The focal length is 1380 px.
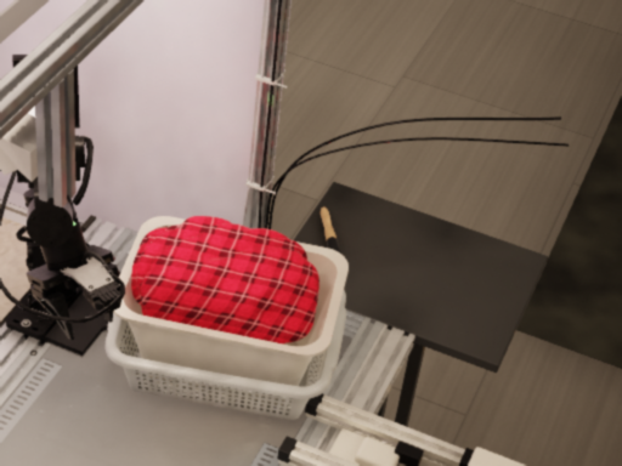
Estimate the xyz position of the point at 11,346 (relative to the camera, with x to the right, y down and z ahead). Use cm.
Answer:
(-47.2, 17.9, 217.2)

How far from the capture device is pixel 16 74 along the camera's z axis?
1.325 metres

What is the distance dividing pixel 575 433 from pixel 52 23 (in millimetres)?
1618

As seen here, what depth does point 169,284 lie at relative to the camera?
1.989 m

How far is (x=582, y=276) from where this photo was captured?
11.717 ft

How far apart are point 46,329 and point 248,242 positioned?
374 mm

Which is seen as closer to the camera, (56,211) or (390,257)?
(56,211)

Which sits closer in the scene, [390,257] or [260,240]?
[260,240]

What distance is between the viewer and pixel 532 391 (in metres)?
3.251

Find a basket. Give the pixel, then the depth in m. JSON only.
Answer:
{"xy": [253, 346], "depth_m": 1.980}

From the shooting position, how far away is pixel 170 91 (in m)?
2.175

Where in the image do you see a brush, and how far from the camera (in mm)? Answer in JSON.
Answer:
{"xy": [327, 223], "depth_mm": 2448}

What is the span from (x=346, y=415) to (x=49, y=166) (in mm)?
791

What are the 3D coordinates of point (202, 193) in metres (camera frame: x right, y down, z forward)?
(-0.180, -0.065, 2.282)

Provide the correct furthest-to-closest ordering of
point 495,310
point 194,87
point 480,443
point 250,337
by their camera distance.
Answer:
point 480,443 > point 495,310 > point 194,87 > point 250,337

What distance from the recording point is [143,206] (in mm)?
2356

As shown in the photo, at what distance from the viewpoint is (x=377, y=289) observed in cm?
235.8

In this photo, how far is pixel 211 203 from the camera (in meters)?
2.286

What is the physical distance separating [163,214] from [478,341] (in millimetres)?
573
